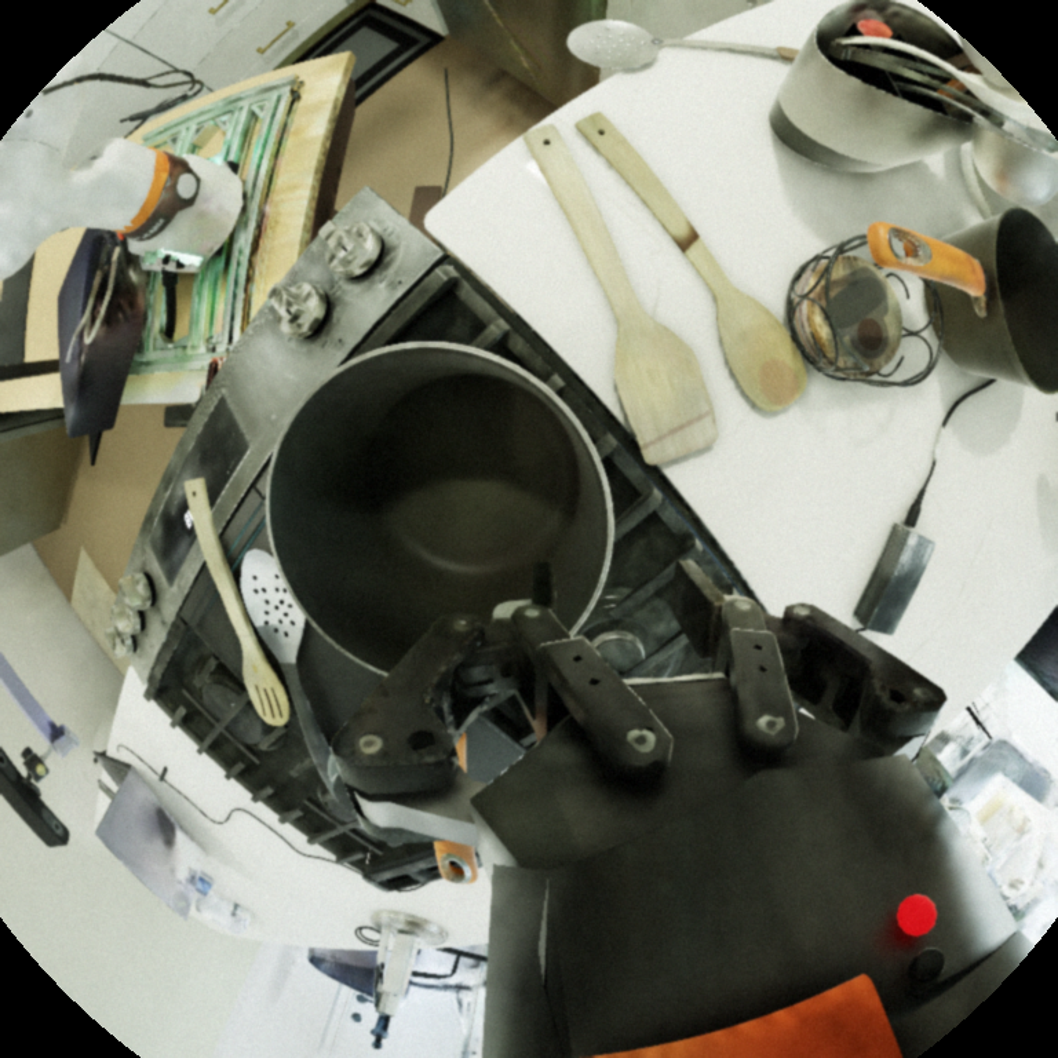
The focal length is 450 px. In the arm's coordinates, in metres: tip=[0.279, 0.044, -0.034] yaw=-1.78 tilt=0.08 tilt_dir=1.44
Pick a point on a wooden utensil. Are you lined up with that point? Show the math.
Wooden utensil: pixel (650, 393)
Spot straight below the gripper: (601, 532)
Error right in the image: about 0.049 m
Error up in the image: about 0.069 m
Image right, in the arm's axes = (cos(yaw), sin(yaw)) = (cos(-1.78), sin(-1.78)) = (-0.208, -0.978)
Image up, in the arm's axes = (-sin(yaw), cos(yaw)) = (0.978, -0.208)
Move = error right * image right + error up * image up = 0.049 * (-0.208, -0.978) + 0.069 * (0.978, -0.208) = (0.057, -0.062) m
New position = tip + move = (0.279, 0.044) + (0.057, -0.062) = (0.336, -0.018) m
Distance to move = sqrt(0.057^2 + (-0.062)^2) = 0.084 m
Lined up (within 0.02 m)? 0.084 >= 0.02, so no
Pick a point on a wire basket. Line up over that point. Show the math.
Wire basket: pixel (828, 269)
Spot straight below the gripper: (601, 532)
Error right in the image: about 0.163 m
Error up in the image: about 0.170 m
Image right, in the arm's axes = (cos(yaw), sin(yaw)) = (cos(-1.78), sin(-1.78)) = (-0.208, -0.978)
Image up, in the arm's axes = (-sin(yaw), cos(yaw)) = (0.978, -0.208)
Move = error right * image right + error up * image up = 0.163 * (-0.208, -0.978) + 0.170 * (0.978, -0.208) = (0.132, -0.195) m
New position = tip + move = (0.279, 0.044) + (0.132, -0.195) = (0.411, -0.151) m
Distance to move = sqrt(0.132^2 + (-0.195)^2) = 0.235 m
Already lined up (within 0.02 m)? 0.235 >= 0.02, so no
